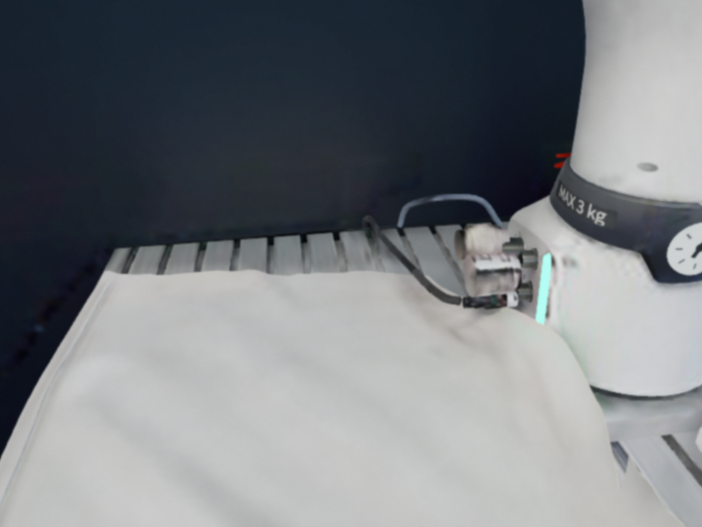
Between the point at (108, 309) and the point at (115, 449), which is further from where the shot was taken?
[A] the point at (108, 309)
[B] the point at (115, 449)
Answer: A
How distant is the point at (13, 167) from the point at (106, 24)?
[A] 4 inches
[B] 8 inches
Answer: B
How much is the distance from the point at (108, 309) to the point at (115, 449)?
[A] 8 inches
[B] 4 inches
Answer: A
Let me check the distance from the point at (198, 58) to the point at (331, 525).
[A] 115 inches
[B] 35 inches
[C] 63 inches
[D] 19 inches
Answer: D
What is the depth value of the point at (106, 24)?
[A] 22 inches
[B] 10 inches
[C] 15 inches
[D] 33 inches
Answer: A
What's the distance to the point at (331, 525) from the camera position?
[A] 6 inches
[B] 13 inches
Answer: B
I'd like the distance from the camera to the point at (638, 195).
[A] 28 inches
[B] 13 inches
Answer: B
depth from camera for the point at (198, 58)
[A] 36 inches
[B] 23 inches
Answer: B
